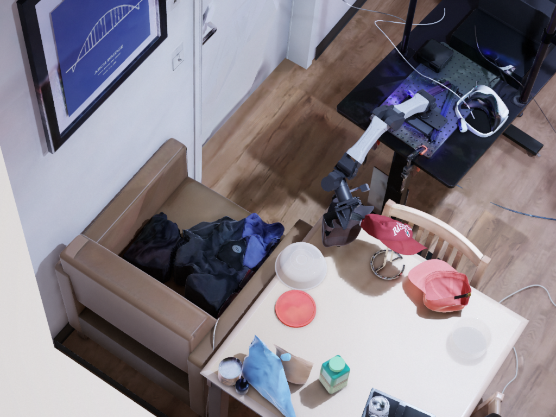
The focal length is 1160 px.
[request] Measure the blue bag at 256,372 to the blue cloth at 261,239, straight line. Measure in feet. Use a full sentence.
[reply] The distance of the blue bag at 256,372 from the blue cloth at 261,239 is about 2.4 ft.
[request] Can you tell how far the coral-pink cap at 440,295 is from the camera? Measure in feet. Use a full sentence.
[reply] The range from the camera to the coral-pink cap at 440,295 is 14.8 ft.
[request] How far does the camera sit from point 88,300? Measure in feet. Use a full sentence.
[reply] In camera coordinates, point 88,300 has a depth of 15.4 ft.
